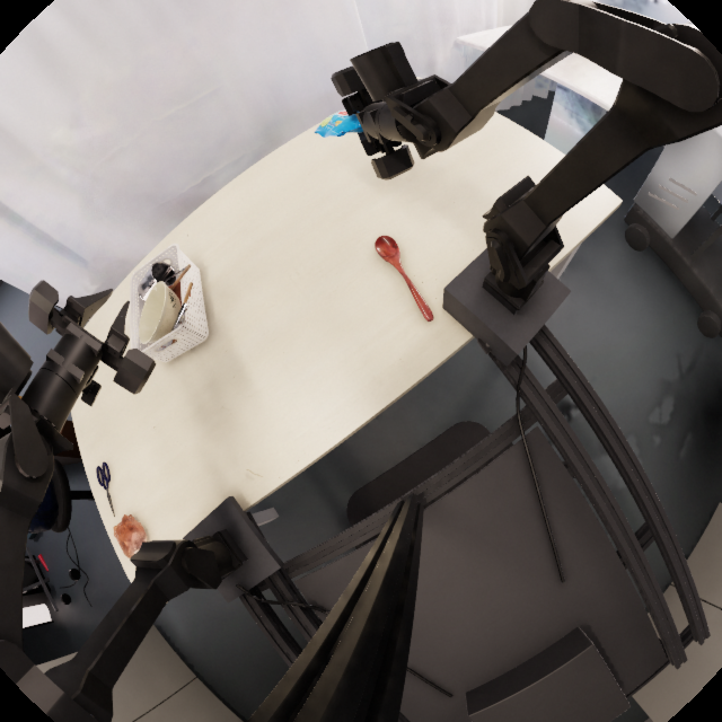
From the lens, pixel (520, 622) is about 14.4 in away.
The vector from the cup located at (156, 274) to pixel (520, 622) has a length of 38.4 in.
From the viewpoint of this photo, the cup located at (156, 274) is 24.0 in away.
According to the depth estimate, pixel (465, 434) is 38.4 in from the camera.
